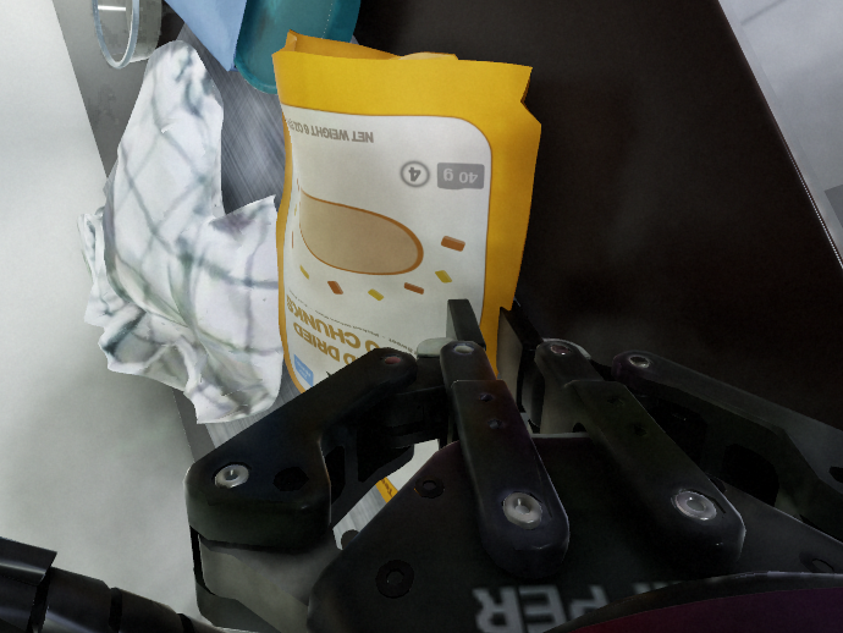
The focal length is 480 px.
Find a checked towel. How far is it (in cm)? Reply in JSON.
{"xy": [165, 199], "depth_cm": 28.0}
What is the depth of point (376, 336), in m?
0.20
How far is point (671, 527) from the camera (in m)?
0.07
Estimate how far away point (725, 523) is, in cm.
6.6
